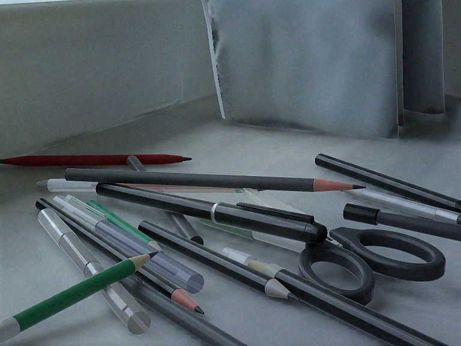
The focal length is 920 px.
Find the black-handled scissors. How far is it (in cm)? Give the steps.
Location: (338, 242)
Edges: (297, 262), (444, 273)
Size in pixels = sqrt((444 - 297)**2 + (273 - 262)**2) = 147 px
True size ~ 6.4 cm
Distance = focal length * true size / size in pixels = 920 * 6.4 / 147 = 40.1 cm
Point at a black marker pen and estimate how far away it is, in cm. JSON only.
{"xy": [156, 202], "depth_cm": 48.9}
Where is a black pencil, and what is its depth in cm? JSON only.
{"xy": [171, 242], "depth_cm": 44.4}
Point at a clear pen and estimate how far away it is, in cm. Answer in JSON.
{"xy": [72, 251], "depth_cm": 41.8}
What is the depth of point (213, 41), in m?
0.75
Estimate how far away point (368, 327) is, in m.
0.35
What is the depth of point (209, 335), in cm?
33.9
